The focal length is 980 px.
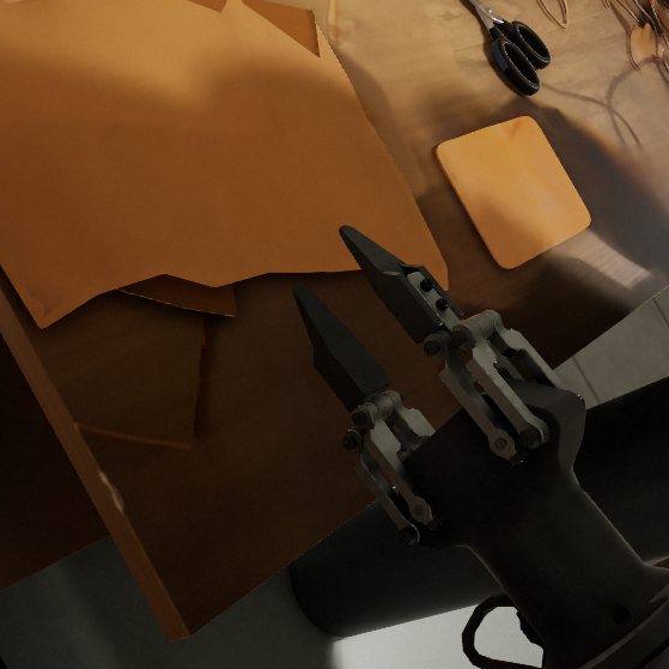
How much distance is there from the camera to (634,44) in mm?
886

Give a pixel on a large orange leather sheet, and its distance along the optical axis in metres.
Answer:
(162, 205), 0.462 metres

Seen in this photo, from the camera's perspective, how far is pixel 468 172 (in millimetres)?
647

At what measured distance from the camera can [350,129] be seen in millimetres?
581

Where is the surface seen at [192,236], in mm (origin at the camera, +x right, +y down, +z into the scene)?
(-68, -47, 469)

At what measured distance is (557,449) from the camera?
36.1 centimetres

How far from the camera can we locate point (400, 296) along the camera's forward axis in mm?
388

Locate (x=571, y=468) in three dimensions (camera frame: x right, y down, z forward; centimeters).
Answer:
(9.1, 5.1, 37.8)

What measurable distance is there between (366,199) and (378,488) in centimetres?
21.1

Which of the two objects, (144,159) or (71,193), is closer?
(71,193)

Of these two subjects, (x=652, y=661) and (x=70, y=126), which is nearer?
(x=652, y=661)

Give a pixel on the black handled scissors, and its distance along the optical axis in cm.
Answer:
(534,54), 74.8 cm

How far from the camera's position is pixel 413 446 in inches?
17.12

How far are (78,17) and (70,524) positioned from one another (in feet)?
0.83

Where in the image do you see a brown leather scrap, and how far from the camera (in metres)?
[640,41], 0.894 metres

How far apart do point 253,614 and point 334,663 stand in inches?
4.31

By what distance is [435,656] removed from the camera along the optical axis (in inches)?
43.93

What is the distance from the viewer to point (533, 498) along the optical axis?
14.51 inches

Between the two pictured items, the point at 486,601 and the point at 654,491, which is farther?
the point at 654,491

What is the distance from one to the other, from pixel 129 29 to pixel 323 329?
19.6 cm
